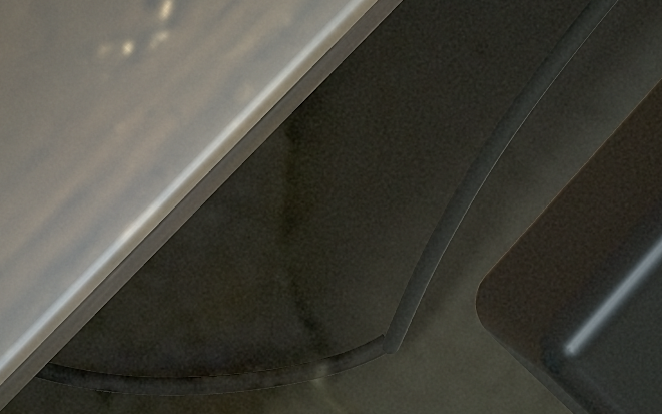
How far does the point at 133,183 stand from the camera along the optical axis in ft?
1.872

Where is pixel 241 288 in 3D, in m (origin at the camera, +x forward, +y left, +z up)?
(1.442, 0.043, -0.039)

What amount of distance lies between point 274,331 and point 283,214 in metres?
0.057

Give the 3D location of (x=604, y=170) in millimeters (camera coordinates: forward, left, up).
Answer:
(288, -26, 3)

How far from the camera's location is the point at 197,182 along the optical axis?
57.1cm

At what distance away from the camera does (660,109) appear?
28.8cm

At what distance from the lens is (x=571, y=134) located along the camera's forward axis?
1.442m

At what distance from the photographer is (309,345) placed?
1.437 meters

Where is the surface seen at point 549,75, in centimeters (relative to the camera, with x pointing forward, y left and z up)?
(109.8, -8.0, 4.8)

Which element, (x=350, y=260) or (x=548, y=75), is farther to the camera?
(x=350, y=260)

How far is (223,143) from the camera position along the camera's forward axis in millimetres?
571

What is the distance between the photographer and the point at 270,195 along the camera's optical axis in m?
1.446

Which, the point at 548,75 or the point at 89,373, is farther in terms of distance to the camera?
the point at 89,373

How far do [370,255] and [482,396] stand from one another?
8.7 cm

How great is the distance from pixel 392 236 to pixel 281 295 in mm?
60

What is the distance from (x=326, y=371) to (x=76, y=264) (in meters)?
0.861

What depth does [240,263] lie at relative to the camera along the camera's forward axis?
56.81 inches

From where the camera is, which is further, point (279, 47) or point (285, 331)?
point (285, 331)

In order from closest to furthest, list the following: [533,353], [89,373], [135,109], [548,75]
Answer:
[533,353], [135,109], [548,75], [89,373]

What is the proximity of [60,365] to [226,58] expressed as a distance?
0.876 meters

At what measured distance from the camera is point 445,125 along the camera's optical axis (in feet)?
4.744

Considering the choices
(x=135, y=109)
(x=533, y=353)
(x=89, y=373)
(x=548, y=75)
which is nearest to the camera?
(x=533, y=353)

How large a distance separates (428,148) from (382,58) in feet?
0.162
